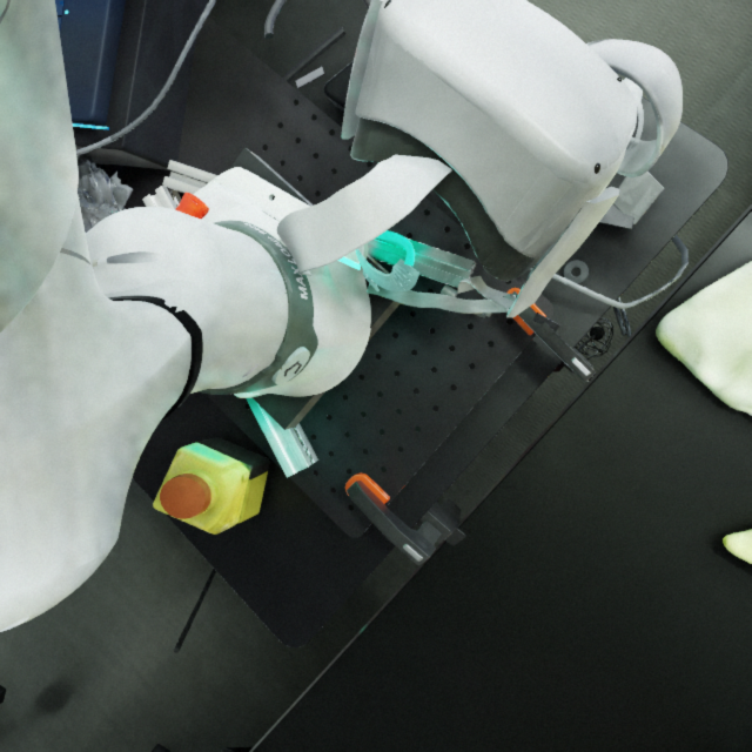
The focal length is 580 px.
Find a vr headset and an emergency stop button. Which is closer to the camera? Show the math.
Vr headset: pixel (542, 167), depth ≈ 30.6 cm
Emergency stop button: pixel (188, 492), depth ≈ 52.4 cm
Compare the depths: 30.6 < 52.4
Closer to the camera: vr headset
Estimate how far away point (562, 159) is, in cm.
30.0
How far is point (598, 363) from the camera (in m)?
1.223
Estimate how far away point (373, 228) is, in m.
0.333
